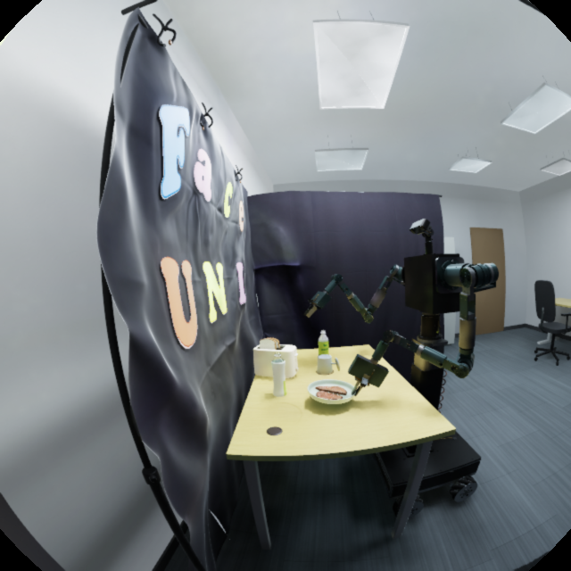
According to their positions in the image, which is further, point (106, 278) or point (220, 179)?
point (220, 179)

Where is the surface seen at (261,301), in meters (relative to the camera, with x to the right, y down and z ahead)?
(-0.213, 0.141, 2.320)

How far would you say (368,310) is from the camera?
1.616m

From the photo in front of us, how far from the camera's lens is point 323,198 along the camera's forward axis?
2258mm

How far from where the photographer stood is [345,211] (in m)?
2.245

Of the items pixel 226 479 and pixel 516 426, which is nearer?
pixel 226 479

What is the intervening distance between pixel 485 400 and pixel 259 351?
2315 mm

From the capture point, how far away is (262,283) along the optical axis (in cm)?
232.2

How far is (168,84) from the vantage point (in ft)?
1.868

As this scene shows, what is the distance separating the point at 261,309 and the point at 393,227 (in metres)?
1.434

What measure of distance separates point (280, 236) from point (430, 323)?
1525 millimetres

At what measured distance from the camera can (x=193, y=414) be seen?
640 millimetres

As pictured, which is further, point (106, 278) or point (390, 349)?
point (390, 349)

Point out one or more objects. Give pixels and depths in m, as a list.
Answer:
- white bottle [277,392]: 1.121 m
- pale green plate [310,388]: 1.080 m

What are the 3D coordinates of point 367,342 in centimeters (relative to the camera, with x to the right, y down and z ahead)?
(76.0, 52.8, 228.8)

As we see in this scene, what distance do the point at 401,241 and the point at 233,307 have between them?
1.645m

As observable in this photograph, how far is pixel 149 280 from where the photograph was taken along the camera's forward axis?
57.2cm

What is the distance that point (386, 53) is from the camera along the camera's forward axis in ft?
3.401
